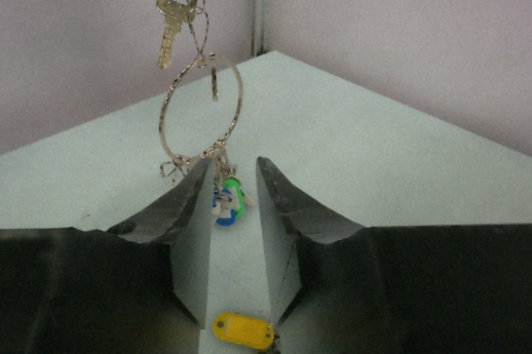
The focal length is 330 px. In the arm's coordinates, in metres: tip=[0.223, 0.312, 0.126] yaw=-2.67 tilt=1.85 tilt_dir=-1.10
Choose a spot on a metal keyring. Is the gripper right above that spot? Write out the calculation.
Metal keyring: at (213, 151)
Where the gripper would land: (237, 326)
Offset right in the picture ≈ -0.018 m
Offset up in the picture ≈ 0.103 m
Picture right, in the arm's axes = (cos(yaw), sin(yaw)) = (cos(-2.67), sin(-2.67)) = (-0.891, -0.454)
Picture up, in the arm's axes = (-sin(yaw), cos(yaw)) = (0.454, -0.891)
Move = offset right × picture right + offset up × picture up = -0.018 × (-0.891, -0.454) + 0.103 × (0.454, -0.891) = (0.063, -0.084) m
New position = tip + move = (0.223, 0.312) + (0.063, -0.084) = (0.286, 0.228) m
Distance to move = √(0.063² + (-0.084)²) = 0.105 m
Lined up (within 0.02 m)? 0.105 ≥ 0.02, so no
